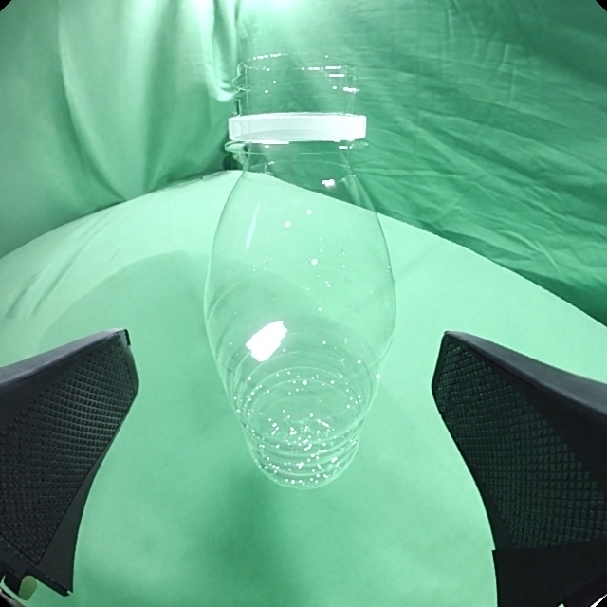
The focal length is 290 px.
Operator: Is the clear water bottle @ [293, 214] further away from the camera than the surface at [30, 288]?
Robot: No.
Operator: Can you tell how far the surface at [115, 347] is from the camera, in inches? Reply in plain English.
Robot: The camera sees the surface at [115, 347] at a depth of 2.6 inches.
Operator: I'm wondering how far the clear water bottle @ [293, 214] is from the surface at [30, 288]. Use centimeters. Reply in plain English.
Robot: The Euclidean distance from the surface at [30, 288] to the clear water bottle @ [293, 214] measures 47.5 centimeters.
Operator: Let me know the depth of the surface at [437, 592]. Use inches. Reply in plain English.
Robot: The surface at [437, 592] has a depth from the camera of 3.3 inches.
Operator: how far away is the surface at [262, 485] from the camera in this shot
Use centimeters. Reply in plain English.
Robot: Measured from the camera, the surface at [262, 485] is 14.1 centimeters away.
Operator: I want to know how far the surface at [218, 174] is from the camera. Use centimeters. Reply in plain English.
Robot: The distance from the camera to the surface at [218, 174] is 68.3 centimeters.
